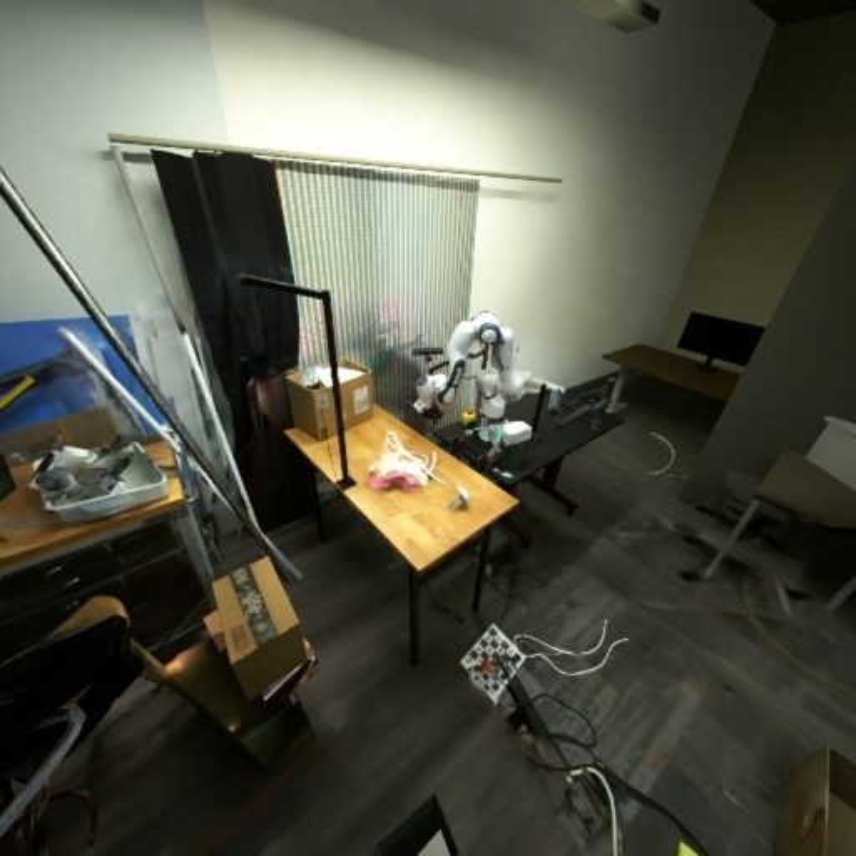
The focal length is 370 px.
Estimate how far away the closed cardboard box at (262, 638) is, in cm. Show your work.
Actual size ~ 41.5 cm
Edges: (231, 571), (281, 678)
Size in the image = sqrt((281 - 231)**2 + (678 - 571)**2) = 118 px
Depth = focal length * actual size / size in the image = 370 * 41.5 / 118 = 130.1 cm
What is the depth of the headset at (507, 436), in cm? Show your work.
Actual size ~ 21.9 cm
Edges: (490, 440), (531, 432)
Size in the image = sqrt((531 - 490)**2 + (440 - 432)**2) = 42 px
Depth = focal length * actual size / size in the image = 370 * 21.9 / 42 = 192.9 cm
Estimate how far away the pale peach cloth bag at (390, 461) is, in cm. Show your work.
Actual size ~ 18.4 cm
Edges: (376, 475), (403, 449)
Size in the image = sqrt((403 - 376)**2 + (475 - 449)**2) = 37 px
Depth = focal length * actual size / size in the image = 370 * 18.4 / 37 = 184.0 cm
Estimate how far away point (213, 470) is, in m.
1.676
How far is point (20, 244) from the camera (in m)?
1.465
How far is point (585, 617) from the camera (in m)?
2.171
